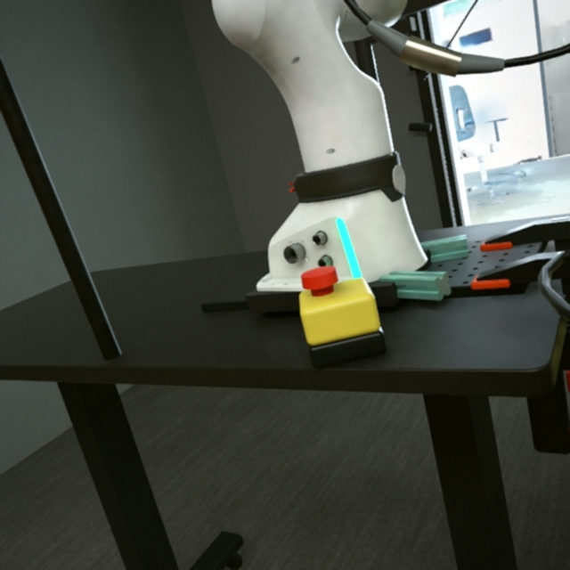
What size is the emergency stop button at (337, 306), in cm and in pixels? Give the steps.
Real size ≈ 9.4 cm
Edges: (329, 266), (349, 360)
Size in the image = sqrt((349 - 329)^2 + (360 - 266)^2) = 96 px
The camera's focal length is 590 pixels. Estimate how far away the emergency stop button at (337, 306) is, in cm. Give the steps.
Depth = focal length * real size / size in the image = 590 * 9.4 / 96 = 57.8 cm
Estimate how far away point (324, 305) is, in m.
0.552
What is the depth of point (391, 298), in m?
0.657
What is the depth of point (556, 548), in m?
1.396
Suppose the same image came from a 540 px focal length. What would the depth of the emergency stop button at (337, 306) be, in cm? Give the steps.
Depth = focal length * real size / size in the image = 540 * 9.4 / 96 = 52.9 cm
